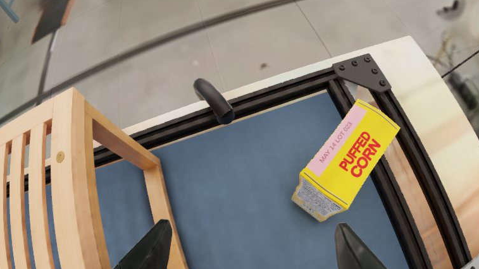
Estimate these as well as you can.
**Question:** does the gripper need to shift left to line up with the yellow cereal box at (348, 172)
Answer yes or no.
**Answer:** no

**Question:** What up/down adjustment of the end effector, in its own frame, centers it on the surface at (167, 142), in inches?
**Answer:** 2.9 in down

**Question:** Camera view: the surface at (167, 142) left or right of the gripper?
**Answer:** left

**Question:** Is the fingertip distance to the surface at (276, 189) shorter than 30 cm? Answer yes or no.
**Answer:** yes

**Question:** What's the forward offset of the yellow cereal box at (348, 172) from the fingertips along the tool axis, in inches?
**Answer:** approx. 2.0 in

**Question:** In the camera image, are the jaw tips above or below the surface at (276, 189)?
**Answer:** below

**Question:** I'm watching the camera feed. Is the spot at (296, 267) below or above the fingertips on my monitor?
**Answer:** below

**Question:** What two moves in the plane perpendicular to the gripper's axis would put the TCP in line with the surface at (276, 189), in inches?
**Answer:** 0.8 in to the right, 4.0 in down

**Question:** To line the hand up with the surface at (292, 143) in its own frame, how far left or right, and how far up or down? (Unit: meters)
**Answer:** 0.042 m to the right, 0.069 m down

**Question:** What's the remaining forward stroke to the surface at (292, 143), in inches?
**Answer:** approx. 7.1 in

